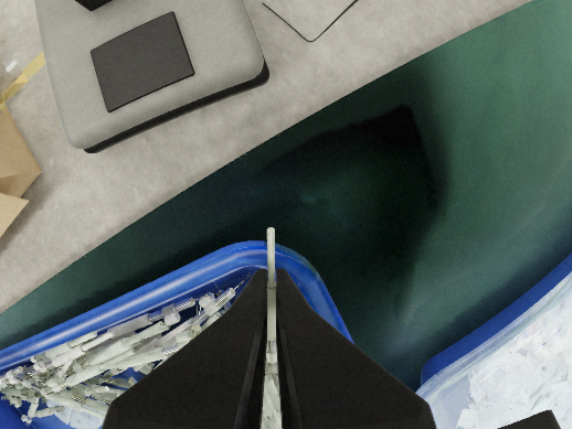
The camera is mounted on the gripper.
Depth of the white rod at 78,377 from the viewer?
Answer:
~4.7 in
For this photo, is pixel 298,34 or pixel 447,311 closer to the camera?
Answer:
Pixel 447,311
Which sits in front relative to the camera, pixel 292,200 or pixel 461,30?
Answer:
Pixel 292,200
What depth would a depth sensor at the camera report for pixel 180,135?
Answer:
~31.5 in
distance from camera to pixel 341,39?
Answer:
~30.3 in
